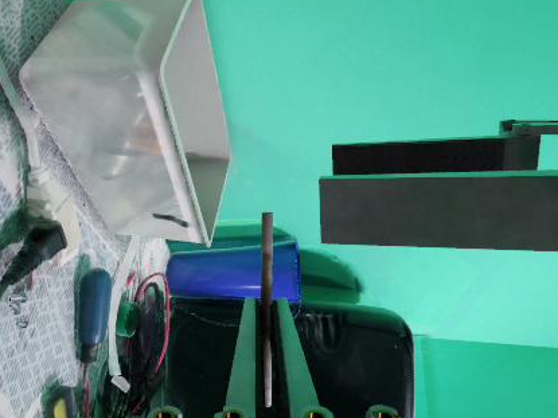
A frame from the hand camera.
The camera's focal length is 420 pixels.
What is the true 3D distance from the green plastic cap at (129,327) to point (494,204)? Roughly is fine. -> ~35 cm
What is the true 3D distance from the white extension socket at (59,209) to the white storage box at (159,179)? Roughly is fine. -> ~7 cm
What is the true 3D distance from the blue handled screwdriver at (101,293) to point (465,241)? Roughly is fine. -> ~26 cm
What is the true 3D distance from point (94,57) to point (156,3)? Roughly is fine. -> ~6 cm
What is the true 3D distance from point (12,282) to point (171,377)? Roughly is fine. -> ~32 cm
